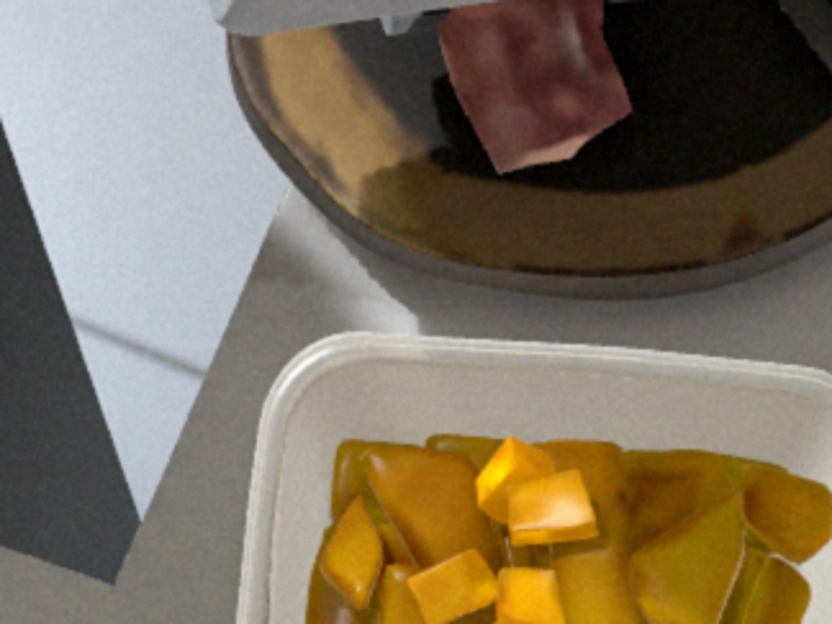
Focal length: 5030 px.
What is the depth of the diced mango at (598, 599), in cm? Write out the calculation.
Real size ≈ 2.0 cm
Endpoints: (562, 605), (633, 595)
Apparent size = √((633 − 562)² + (605 − 595)²) = 72 px
Depth = focal length × real size ÷ apparent size = 5030 × 2.0 ÷ 72 = 139.7 cm
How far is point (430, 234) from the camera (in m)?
1.41
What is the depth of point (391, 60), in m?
1.42
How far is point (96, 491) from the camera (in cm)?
221.0
